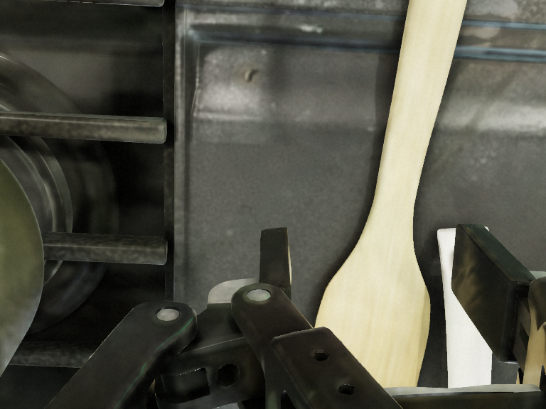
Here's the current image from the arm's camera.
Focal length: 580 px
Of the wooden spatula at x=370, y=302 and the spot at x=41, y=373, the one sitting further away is the spot at x=41, y=373.
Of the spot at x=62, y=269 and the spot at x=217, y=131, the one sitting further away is the spot at x=62, y=269.
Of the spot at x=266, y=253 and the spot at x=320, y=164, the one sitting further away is the spot at x=320, y=164.
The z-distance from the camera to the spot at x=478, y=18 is 24.9 centimeters.
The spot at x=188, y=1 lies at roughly 24.6 centimeters from the camera.
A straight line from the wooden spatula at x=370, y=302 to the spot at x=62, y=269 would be 17.4 centimeters long.
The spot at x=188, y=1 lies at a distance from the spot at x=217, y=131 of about 5.8 centimeters.
